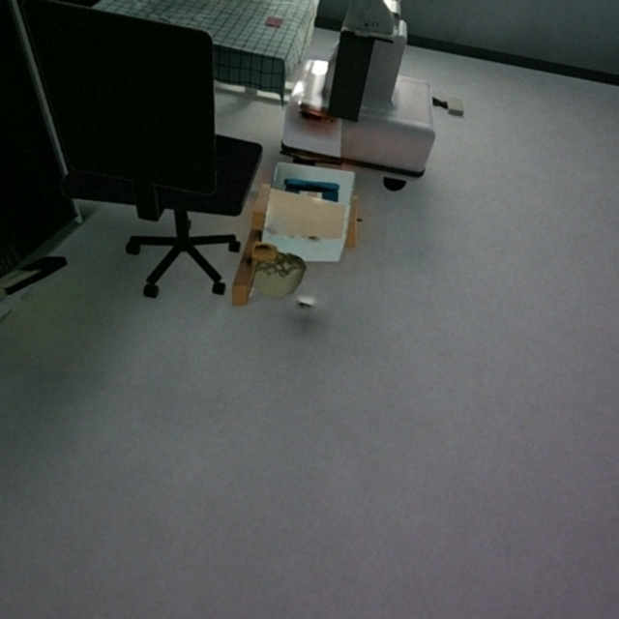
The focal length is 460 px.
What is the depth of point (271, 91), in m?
1.666
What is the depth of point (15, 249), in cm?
171.5
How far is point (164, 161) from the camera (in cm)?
123.2
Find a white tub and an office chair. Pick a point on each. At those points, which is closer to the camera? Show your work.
White tub: pixel (321, 222), depth ≈ 183.3 cm
Office chair: pixel (148, 131), depth ≈ 117.3 cm
Compare the depths: 117.3 < 183.3
Closer to the camera: office chair
